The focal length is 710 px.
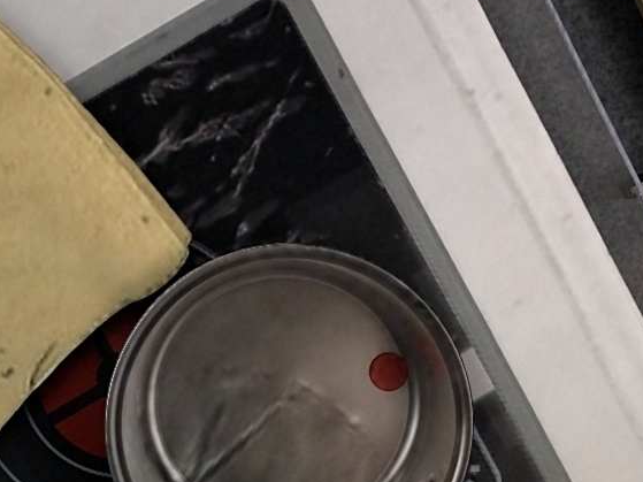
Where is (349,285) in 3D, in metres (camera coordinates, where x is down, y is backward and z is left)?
(0.014, -0.212, -0.008)

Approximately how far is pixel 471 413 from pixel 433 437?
0.023 meters

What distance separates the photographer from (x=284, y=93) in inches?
8.29

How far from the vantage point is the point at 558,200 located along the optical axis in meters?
0.226

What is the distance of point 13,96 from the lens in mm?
193

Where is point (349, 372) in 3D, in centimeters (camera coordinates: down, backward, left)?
(4.0, -21.3, -0.8)

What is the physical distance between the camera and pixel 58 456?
8.05 inches

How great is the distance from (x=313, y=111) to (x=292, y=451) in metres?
0.102

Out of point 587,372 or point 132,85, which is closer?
point 132,85

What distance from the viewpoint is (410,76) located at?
0.219 meters

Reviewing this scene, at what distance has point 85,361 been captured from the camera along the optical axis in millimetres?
205

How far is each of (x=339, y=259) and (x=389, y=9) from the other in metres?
0.082

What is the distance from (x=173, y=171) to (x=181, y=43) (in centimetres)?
3.7

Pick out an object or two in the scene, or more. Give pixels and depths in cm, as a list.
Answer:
- silver metal pan [291,399]: 21.1 cm

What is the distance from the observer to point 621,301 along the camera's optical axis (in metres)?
0.229

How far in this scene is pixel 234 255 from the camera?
18.1 centimetres
